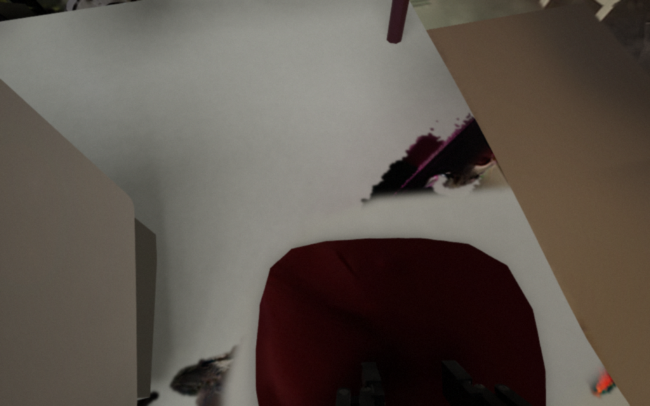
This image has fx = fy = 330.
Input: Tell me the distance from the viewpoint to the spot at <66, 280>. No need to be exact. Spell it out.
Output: thirteen centimetres
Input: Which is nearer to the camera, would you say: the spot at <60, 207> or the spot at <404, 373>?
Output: the spot at <60, 207>
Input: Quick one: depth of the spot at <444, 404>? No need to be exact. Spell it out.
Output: nineteen centimetres
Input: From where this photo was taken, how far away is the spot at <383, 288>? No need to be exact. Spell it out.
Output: twenty-two centimetres
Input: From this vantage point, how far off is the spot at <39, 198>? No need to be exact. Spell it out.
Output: twelve centimetres
